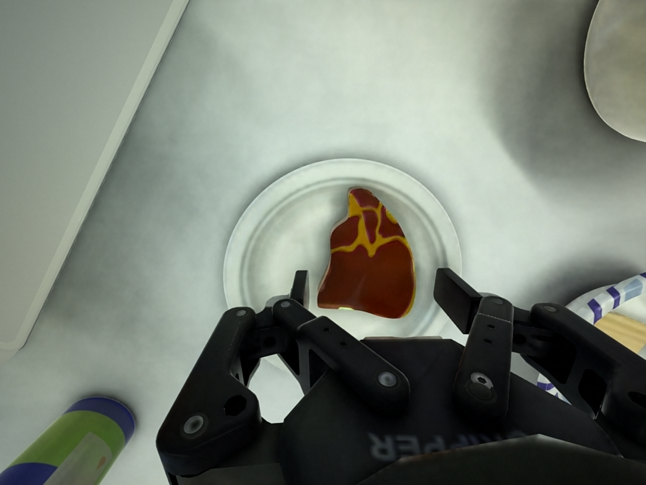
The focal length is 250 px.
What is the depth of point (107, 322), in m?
0.17
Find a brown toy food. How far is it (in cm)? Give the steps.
Position in the image: (357, 269)
Edge pixels: (330, 245), (413, 258)
Apparent span = sqrt((413 - 330)^2 + (258 - 245)^2) = 84 px
Real span ≈ 5.3 cm
Depth = focal length * real span / apparent span = 250 * 5.3 / 84 = 15.8 cm
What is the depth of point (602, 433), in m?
0.06
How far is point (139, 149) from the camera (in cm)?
14.8
